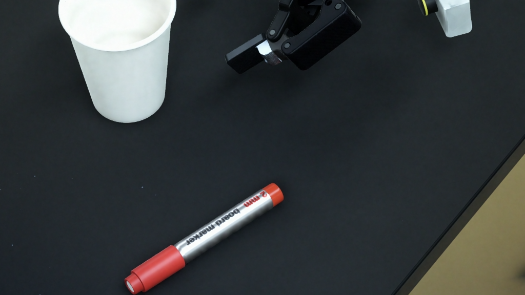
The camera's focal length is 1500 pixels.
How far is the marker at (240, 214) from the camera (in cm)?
119.5
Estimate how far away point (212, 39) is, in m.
1.26
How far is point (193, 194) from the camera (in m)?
1.16
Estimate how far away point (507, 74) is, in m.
1.23
